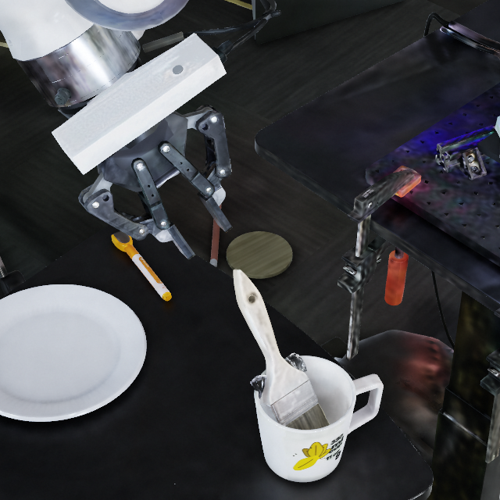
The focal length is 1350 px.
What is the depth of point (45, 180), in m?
2.672
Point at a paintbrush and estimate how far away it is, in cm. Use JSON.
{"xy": [297, 391], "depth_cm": 127.9}
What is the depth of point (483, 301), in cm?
139.9
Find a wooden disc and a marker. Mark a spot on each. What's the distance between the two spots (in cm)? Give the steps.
Wooden disc: at (259, 255), depth ≈ 253.1 cm
Marker: at (156, 284), depth ≈ 146.4 cm
Difference in the image plane ≈ 3.5 cm
Depth difference = 253.1 - 146.4 = 106.7 cm
Total distance = sqrt(difference in the image plane^2 + depth difference^2) = sqrt(3.5^2 + 106.7^2) = 106.8 cm
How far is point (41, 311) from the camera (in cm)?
143.2
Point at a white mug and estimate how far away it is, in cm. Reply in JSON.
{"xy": [284, 456], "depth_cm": 125.9}
